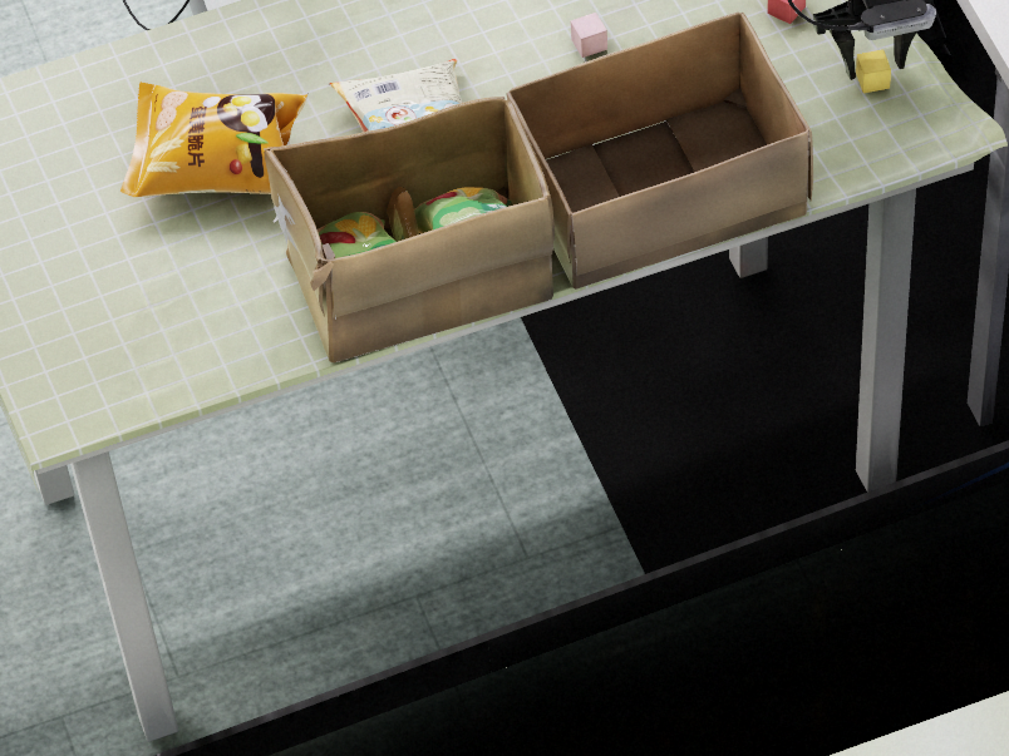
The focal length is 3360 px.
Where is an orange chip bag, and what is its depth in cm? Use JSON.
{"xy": [181, 161], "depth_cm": 398.9}
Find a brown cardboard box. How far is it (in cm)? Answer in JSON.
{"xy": [606, 211], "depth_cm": 384.5}
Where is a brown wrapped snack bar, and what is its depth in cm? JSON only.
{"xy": [394, 210], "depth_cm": 394.2}
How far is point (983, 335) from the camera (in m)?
4.57
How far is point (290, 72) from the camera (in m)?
4.17
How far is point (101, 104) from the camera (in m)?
4.14
